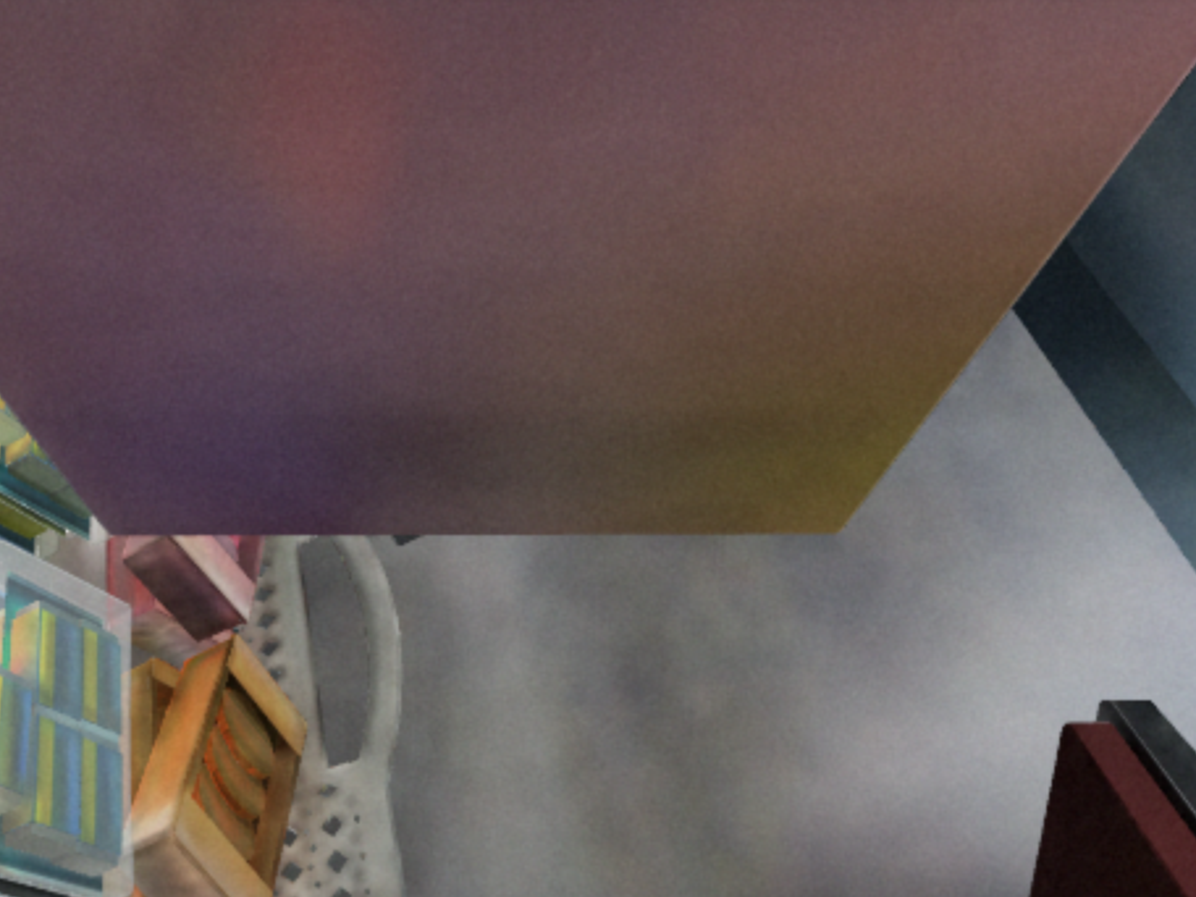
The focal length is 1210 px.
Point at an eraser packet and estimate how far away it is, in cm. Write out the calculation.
Location: (53, 827)
Edges: (24, 883), (53, 567)
Size in the image = √((53 − 24)² + (883 − 567)²) = 317 px
Real size ≈ 9.1 cm
Depth = focal length × real size / size in the image = 1210 × 9.1 / 317 = 34.7 cm
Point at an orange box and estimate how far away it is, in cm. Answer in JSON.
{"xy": [198, 790], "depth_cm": 38.0}
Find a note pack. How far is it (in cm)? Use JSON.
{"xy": [738, 224], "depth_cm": 8.1}
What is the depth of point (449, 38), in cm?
6.5
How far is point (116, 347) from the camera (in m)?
0.096
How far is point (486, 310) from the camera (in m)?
0.091
